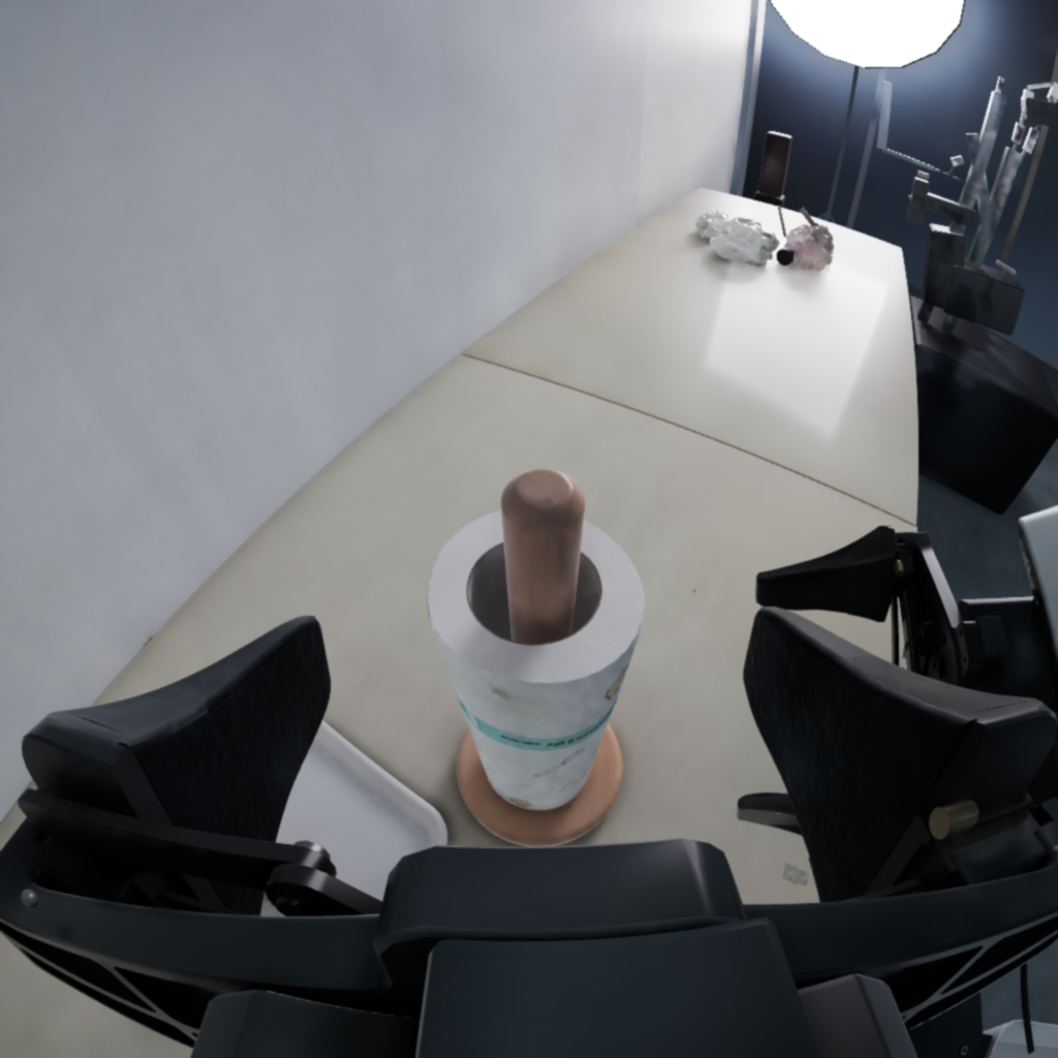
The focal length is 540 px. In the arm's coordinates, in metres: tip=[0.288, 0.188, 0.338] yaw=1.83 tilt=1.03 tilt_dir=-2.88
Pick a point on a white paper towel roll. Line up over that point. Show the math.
White paper towel roll: at (532, 709)
Going straight down, the gripper lands at: (541, 830)
Error right in the picture ≈ -0.003 m
Error up in the picture ≈ 0.017 m
Picture right, in the arm's axes = (cos(yaw), sin(yaw)) = (cos(1.83), sin(1.83)) = (-0.256, 0.967)
Picture up, in the arm's axes = (-sin(yaw), cos(yaw)) = (-0.967, -0.256)
Move = error right × picture right + error up × picture up = -0.003 × (-0.256, 0.967) + 0.017 × (-0.967, -0.256) = (-0.016, -0.007) m
New position = tip + move = (0.288, 0.188) + (-0.016, -0.007) = (0.272, 0.181) m
Length of the move = √((-0.016)² + (-0.007)²) = 0.017 m
Lined up to begin with (within 0.02 m)? 0.017 < 0.02, so yes
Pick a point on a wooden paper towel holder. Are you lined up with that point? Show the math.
Wooden paper towel holder: at (536, 573)
Going straight down, the gripper lands at: (541, 830)
Error right in the picture ≈ 0.000 m
Error up in the picture ≈ 0.044 m
Picture right, in the arm's axes = (cos(yaw), sin(yaw)) = (cos(1.83), sin(1.83)) = (-0.256, 0.967)
Picture up, in the arm's axes = (-sin(yaw), cos(yaw)) = (-0.967, -0.256)
Move = error right × picture right + error up × picture up = 0.000 × (-0.256, 0.967) + 0.044 × (-0.967, -0.256) = (-0.043, -0.011) m
New position = tip + move = (0.288, 0.188) + (-0.043, -0.011) = (0.245, 0.177) m
Length of the move = √((-0.043)² + (-0.011)²) = 0.044 m
Lined up (within 0.02 m)? 0.044 ≥ 0.02, so no
